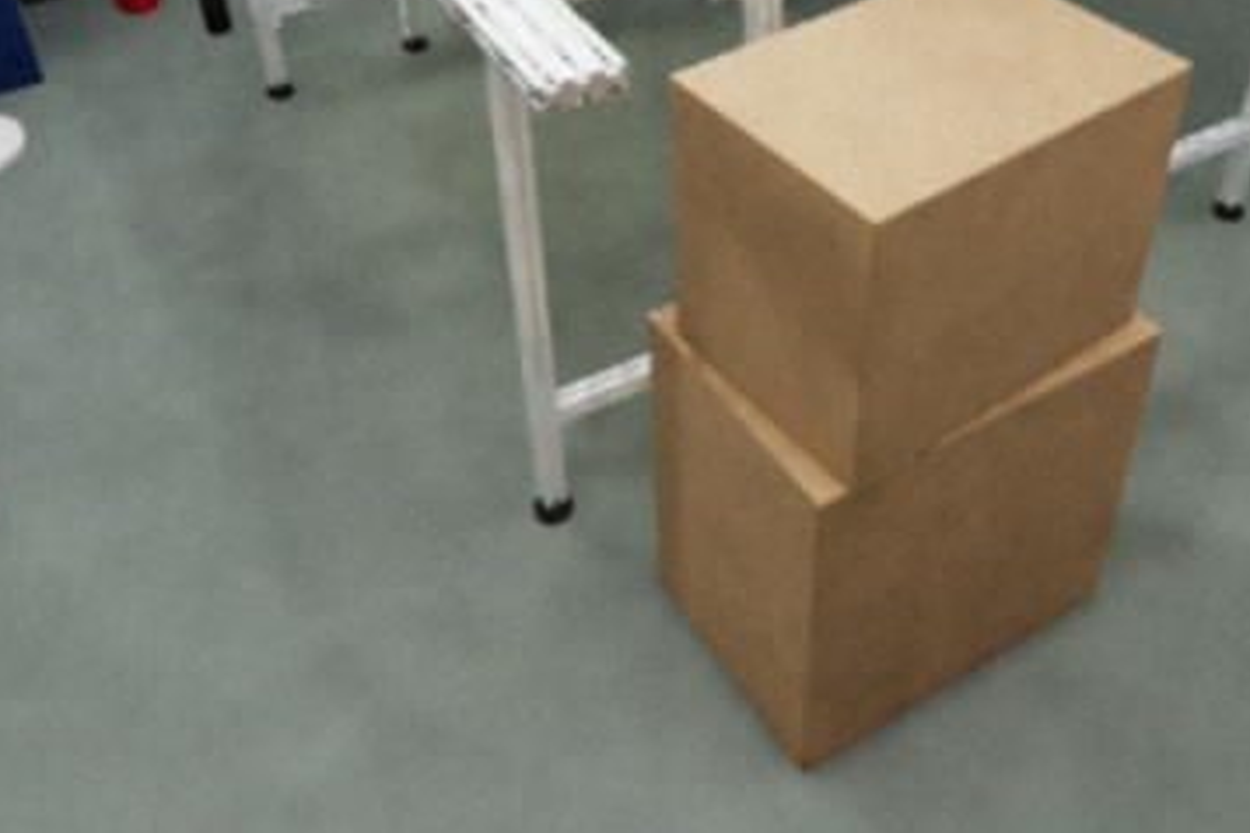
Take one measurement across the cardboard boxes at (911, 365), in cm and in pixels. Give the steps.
Actual span ~ 54.2 cm
Endpoints: (647, 342), (1148, 387)
Span in pixels = sqrt((1148 - 647)**2 + (387 - 342)**2) = 503 px
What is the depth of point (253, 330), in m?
2.135
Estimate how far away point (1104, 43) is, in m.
1.324
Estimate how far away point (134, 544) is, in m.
1.808
